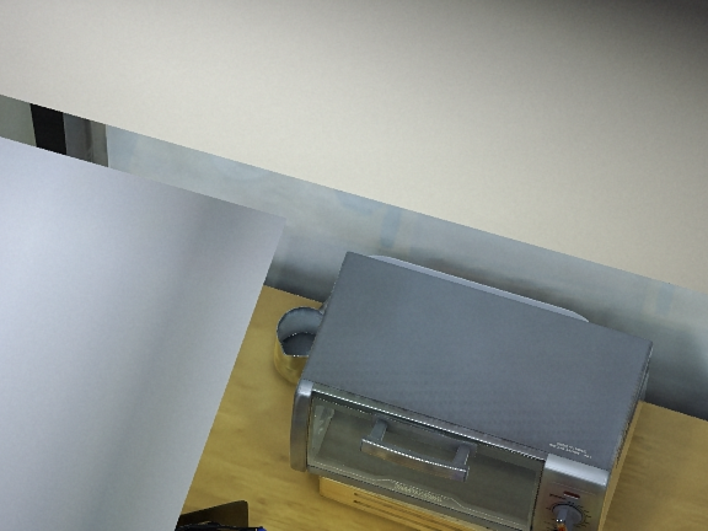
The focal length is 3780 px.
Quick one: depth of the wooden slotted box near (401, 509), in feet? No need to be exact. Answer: 15
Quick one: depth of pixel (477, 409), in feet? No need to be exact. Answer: 15
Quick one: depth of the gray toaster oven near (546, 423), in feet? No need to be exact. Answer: 15
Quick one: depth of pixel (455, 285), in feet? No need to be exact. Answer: 15
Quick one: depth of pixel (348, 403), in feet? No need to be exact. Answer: 15
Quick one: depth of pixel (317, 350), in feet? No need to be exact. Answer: 15
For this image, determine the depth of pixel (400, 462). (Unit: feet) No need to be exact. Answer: 15
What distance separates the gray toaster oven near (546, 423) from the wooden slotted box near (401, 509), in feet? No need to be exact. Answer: 1
